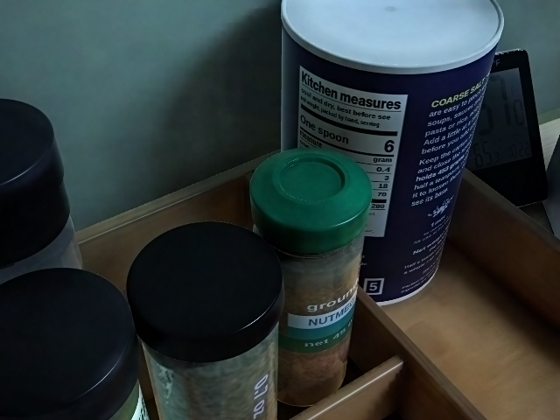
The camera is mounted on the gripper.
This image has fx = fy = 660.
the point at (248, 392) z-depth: 222 millimetres
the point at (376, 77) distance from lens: 237 millimetres
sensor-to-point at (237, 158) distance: 361 millimetres
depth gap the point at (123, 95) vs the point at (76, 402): 129 millimetres
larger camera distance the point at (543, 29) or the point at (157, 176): the point at (543, 29)
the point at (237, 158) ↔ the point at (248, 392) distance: 166 millimetres
